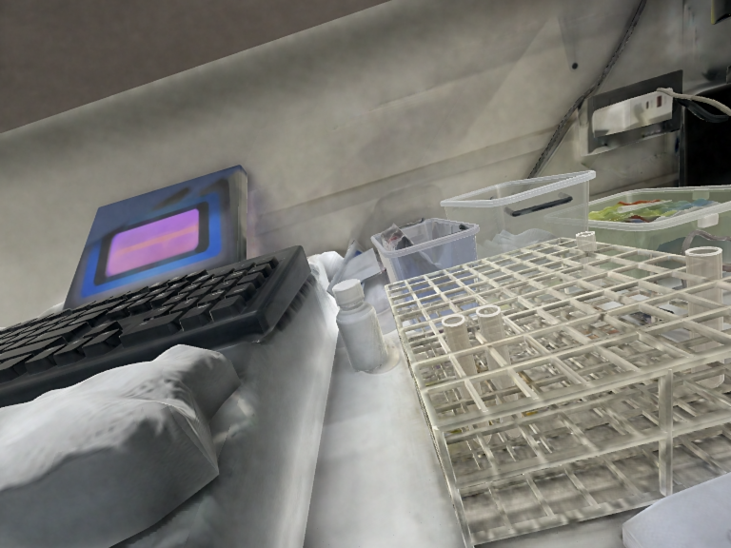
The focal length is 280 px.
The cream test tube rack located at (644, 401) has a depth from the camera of 6.2 inches.
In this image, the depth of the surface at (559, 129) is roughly 15.6 inches.
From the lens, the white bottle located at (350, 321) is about 9.8 inches away.
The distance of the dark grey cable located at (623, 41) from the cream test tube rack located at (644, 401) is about 19.3 inches.
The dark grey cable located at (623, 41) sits 14.9 inches from the camera.
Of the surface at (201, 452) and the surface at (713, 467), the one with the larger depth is the surface at (713, 467).
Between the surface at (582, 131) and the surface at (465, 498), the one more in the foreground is the surface at (465, 498).
